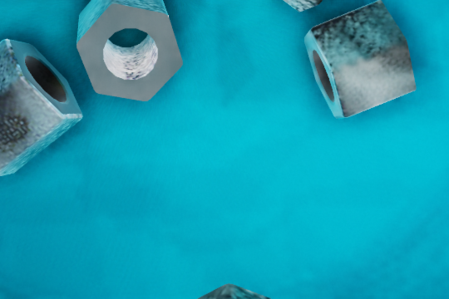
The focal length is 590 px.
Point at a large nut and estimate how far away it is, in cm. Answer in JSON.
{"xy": [25, 115], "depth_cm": 11.2}
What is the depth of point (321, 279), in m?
0.166
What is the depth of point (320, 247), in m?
0.162
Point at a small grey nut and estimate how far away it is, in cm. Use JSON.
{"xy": [157, 51], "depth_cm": 10.9}
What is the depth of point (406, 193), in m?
0.156
